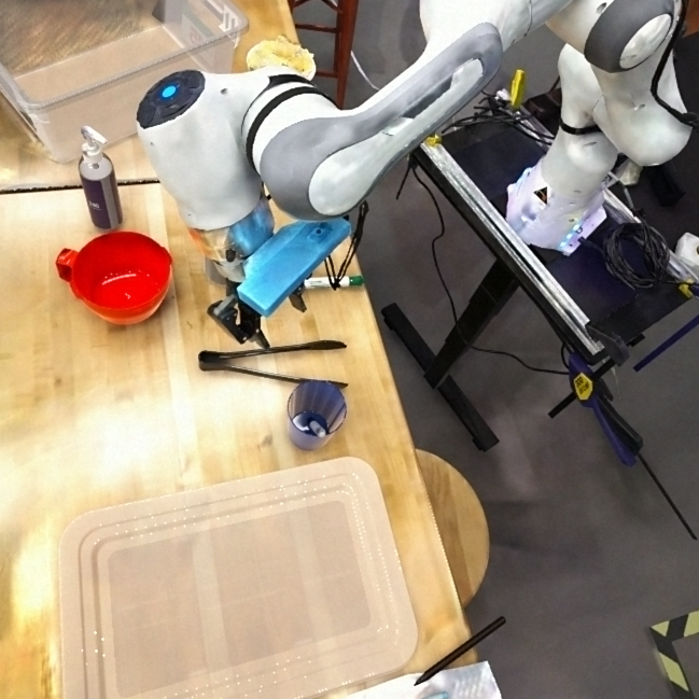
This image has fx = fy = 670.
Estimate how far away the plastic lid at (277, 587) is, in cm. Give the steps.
Actual size ≈ 42.1 cm
Endpoints: (60, 633), (400, 562)
Apparent size = sqrt((400 - 60)^2 + (633 - 562)^2) = 347 px
Distance = focal length * actual size / apparent size = 670 * 42.1 / 347 = 81.3 cm
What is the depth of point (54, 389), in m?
0.946
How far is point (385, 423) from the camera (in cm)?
102.2
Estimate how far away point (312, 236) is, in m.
0.686
